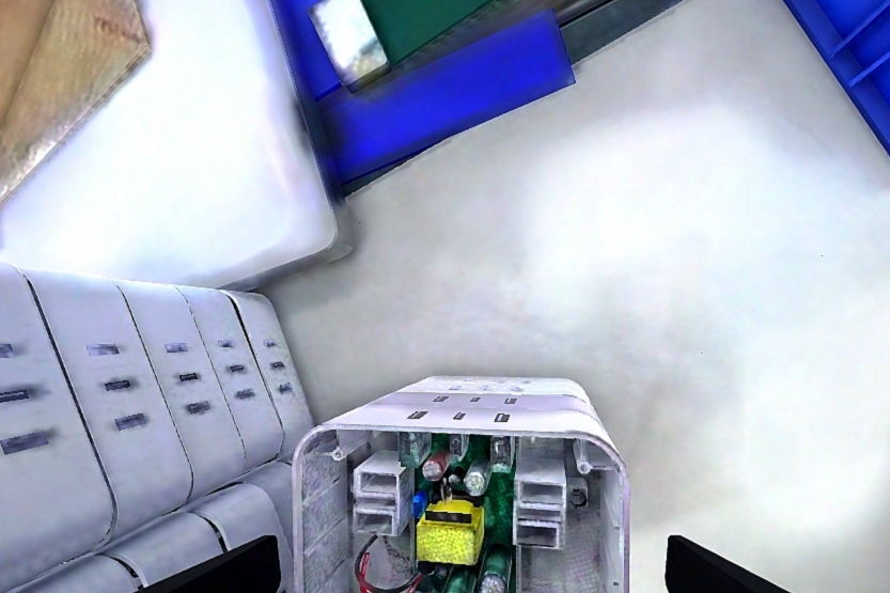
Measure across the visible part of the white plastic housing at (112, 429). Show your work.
Real span ≈ 8.8 cm
Edges: (86, 273), (130, 531)
Span in pixels = sqrt((130 - 86)^2 + (531 - 273)^2) = 262 px
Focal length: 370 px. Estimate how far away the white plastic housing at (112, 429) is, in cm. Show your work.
Distance from the camera = focal length * real span / span in pixels = 370 * 8.8 / 262 = 12.4 cm
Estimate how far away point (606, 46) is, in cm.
18.3
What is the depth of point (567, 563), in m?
0.117
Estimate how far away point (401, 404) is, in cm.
12.6
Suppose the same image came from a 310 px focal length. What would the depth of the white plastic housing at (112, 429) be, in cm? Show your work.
Distance from the camera = focal length * real span / span in pixels = 310 * 8.8 / 262 = 10.4 cm
